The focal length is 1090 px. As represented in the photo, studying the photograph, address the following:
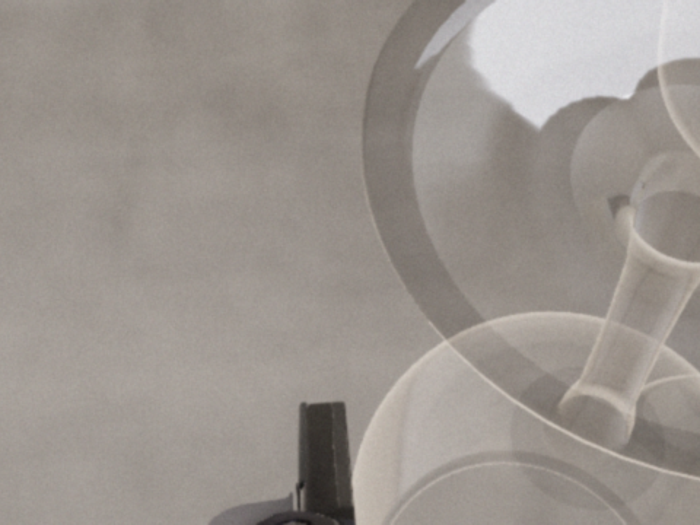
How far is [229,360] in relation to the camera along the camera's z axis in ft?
0.866

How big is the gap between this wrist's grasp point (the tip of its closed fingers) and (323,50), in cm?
10.8

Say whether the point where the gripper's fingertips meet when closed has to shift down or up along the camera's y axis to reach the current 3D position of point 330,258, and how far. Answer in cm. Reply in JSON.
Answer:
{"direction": "up", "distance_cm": 2.8}

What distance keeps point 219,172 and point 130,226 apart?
0.081ft

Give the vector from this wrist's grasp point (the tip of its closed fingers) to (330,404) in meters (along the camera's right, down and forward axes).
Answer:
(-0.031, -0.007, -0.011)

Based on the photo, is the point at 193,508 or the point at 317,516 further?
the point at 193,508

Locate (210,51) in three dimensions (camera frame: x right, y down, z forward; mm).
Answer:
(-31, -46, 240)

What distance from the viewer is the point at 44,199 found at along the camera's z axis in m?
0.249

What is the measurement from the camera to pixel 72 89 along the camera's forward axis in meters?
0.241

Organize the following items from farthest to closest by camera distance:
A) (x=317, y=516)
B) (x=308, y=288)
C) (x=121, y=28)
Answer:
(x=308, y=288)
(x=121, y=28)
(x=317, y=516)

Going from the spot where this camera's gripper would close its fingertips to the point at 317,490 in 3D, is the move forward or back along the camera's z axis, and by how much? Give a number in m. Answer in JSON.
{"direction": "back", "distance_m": 0.035}

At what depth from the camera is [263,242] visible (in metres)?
0.254

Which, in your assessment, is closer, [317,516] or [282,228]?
[317,516]

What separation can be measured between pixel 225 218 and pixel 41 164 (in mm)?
43

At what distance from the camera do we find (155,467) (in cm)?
27.3

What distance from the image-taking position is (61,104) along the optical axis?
0.242m

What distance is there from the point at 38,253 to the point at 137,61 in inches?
2.01

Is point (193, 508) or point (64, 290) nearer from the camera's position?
point (64, 290)

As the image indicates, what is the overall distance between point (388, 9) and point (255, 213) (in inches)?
2.17

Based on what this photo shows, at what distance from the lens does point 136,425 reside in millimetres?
269

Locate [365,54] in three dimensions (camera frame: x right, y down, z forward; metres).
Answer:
(0.003, -0.046, 0.241)

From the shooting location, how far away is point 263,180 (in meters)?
0.249

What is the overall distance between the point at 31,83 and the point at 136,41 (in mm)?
25

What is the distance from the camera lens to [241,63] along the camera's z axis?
24.1 centimetres

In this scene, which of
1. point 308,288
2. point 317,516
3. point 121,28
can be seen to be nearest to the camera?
point 317,516

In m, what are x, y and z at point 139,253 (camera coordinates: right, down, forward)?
(-0.049, -0.002, 0.254)

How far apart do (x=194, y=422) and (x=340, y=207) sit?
0.215 feet
